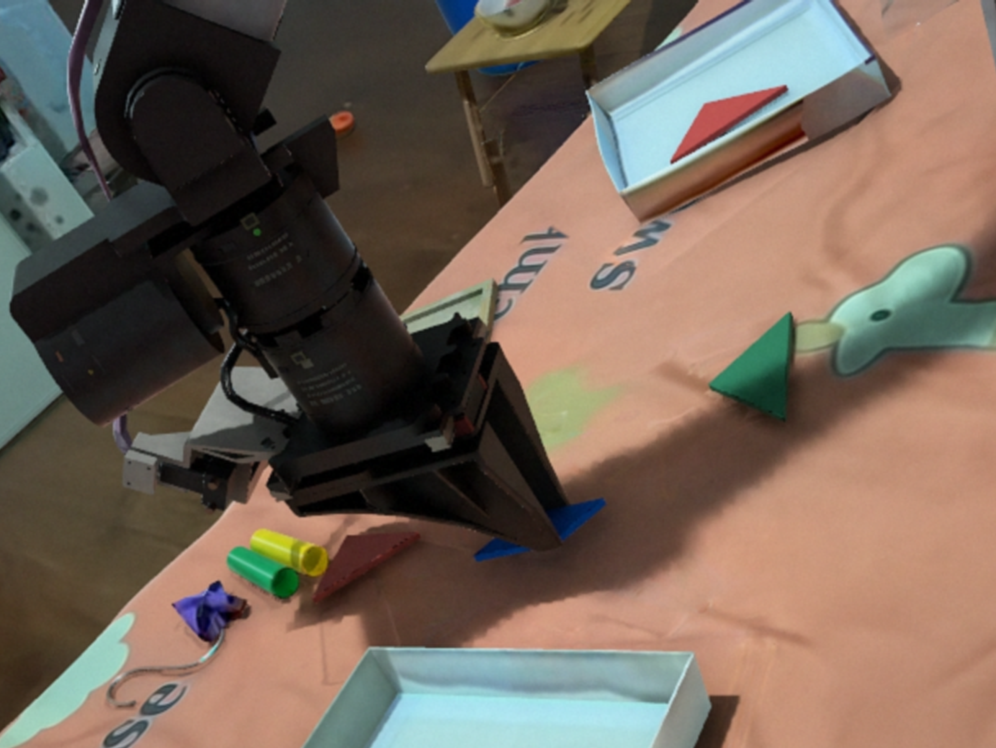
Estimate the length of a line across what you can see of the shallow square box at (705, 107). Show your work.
Real size ≈ 17.3 cm
Edge pixels: (602, 160), (855, 31)
Size in the image = √((855 - 602)² + (160 - 31)²) = 284 px
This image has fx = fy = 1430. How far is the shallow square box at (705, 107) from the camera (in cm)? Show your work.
Depth = focal length × real size / size in the image = 1430 × 17.3 / 284 = 87.1 cm
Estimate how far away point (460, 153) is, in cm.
232.6
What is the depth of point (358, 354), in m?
0.588
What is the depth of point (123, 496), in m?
1.936
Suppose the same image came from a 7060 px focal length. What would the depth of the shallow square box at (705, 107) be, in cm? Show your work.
Depth = focal length × real size / size in the image = 7060 × 17.3 / 284 = 430.1 cm
